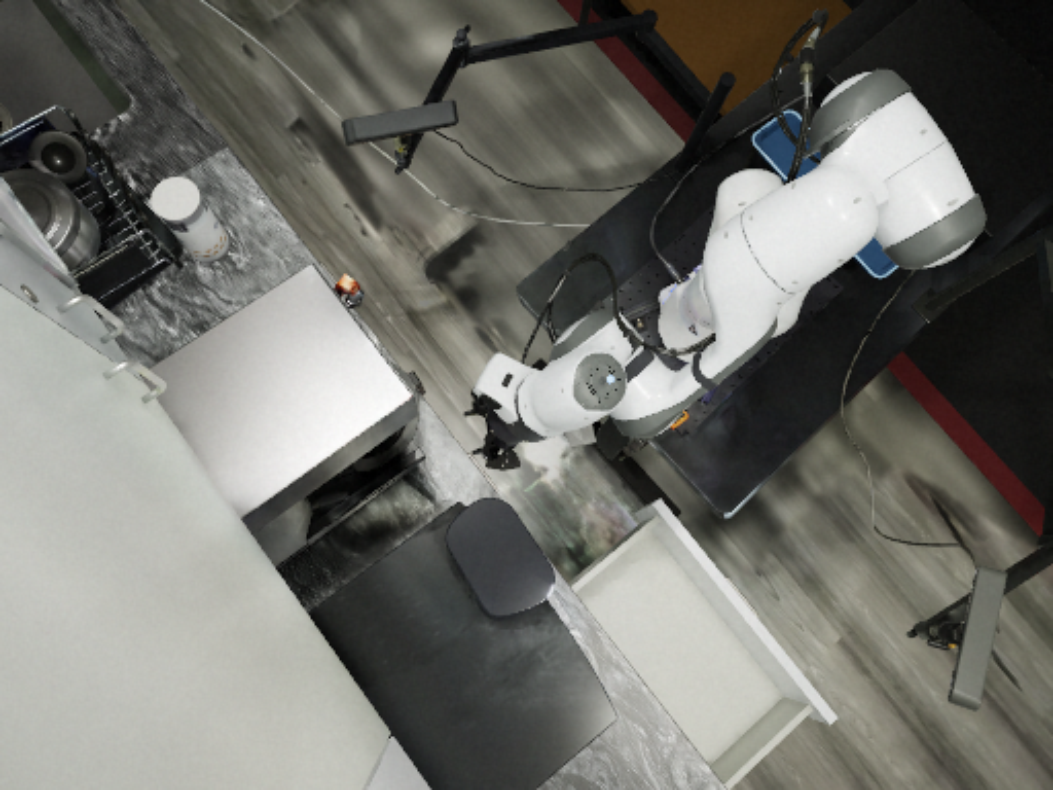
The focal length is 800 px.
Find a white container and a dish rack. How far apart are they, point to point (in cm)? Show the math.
White container: pixel (169, 202), depth: about 129.3 cm
Dish rack: pixel (101, 272), depth: about 131.1 cm
Difference across the image: about 16.2 cm
Depth difference = 131.1 - 129.3 = 1.8 cm
Straight-line distance = sqrt(difference across the image^2 + depth difference^2) = sqrt(16.2^2 + 1.8^2) = 16.3 cm
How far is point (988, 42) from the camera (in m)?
1.660
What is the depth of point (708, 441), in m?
1.509
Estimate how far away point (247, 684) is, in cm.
53.4
